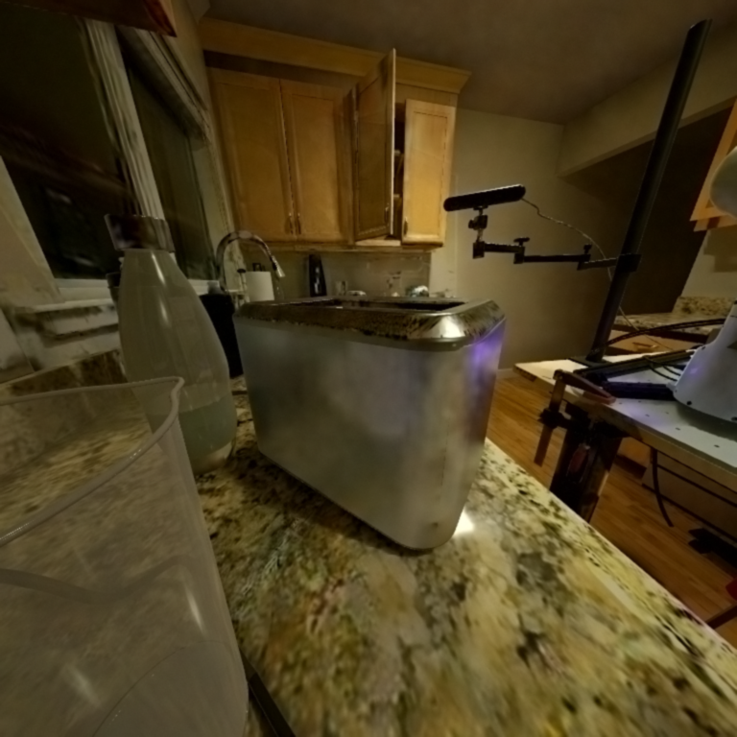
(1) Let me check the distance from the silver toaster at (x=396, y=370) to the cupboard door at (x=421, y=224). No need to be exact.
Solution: 198 cm.
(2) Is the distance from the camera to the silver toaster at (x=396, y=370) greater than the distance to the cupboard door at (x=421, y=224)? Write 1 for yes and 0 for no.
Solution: 0
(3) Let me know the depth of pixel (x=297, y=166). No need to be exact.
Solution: 148 cm.
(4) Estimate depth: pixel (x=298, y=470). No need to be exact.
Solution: 26 cm.
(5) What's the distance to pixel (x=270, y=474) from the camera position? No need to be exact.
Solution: 29 cm.
